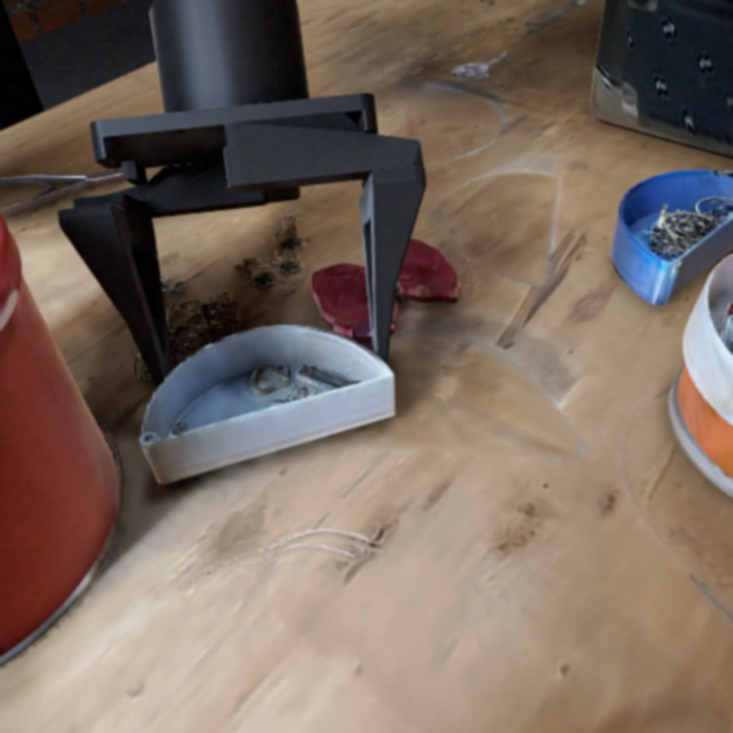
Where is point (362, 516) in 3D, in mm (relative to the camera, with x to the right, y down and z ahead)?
(-1, 56, 270)

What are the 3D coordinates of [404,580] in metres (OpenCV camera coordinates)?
(0.013, 0.075, 0.251)

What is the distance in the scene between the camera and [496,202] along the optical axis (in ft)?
1.363

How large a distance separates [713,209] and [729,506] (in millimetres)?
197

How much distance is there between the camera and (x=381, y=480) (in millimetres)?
281

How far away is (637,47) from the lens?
1.395ft

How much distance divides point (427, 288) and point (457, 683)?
0.185 meters

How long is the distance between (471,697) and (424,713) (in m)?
0.016

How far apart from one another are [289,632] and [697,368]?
17.3 centimetres

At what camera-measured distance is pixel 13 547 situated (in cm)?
21.7

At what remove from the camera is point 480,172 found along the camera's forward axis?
440mm

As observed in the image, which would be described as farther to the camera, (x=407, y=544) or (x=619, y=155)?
(x=619, y=155)

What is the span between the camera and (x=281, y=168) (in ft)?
0.838

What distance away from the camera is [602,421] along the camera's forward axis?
0.974ft

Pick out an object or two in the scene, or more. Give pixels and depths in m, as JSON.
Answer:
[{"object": "pale grey half round tray", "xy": [198, 381], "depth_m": 0.302}, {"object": "white organizer stand", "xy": [699, 458], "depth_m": 0.275}]

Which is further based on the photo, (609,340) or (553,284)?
(553,284)

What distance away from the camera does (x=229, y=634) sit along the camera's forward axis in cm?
24.0

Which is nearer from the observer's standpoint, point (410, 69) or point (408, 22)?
point (410, 69)
